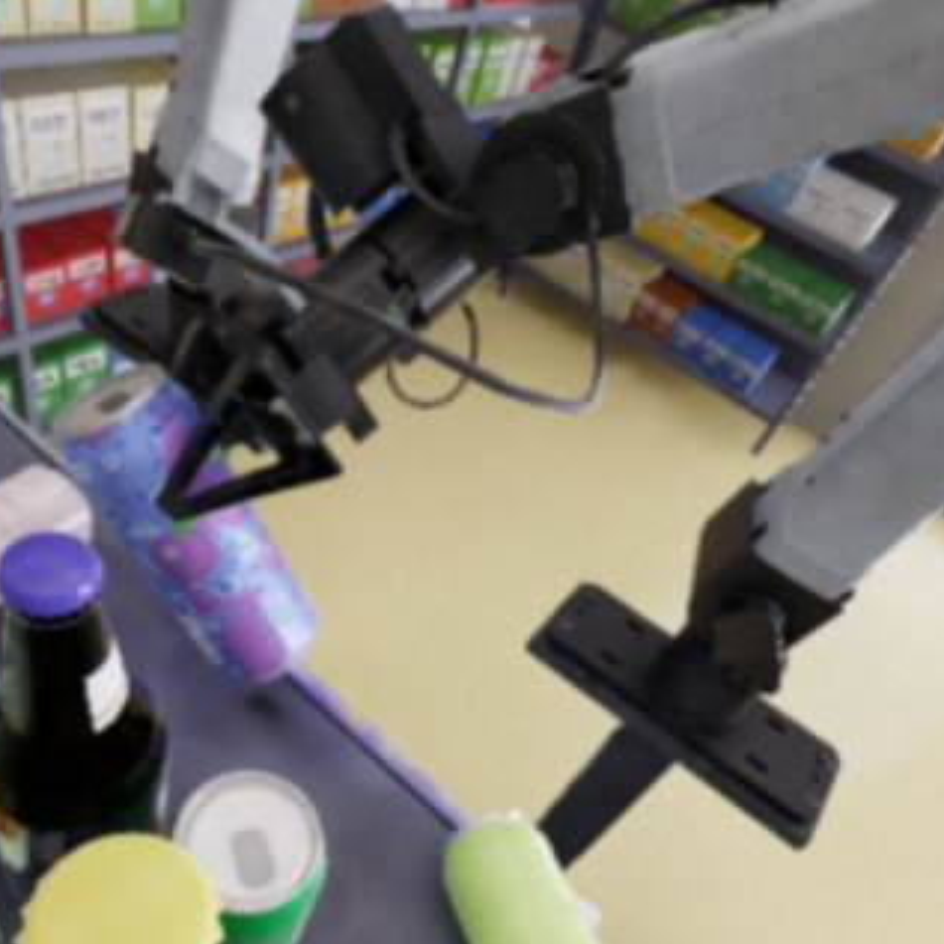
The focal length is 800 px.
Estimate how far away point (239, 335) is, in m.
0.362
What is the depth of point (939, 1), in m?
0.263
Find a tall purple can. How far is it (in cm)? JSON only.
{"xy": [108, 433], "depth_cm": 34.6}
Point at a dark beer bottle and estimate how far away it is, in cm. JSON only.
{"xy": [75, 701], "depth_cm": 26.4}
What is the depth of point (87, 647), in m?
0.253
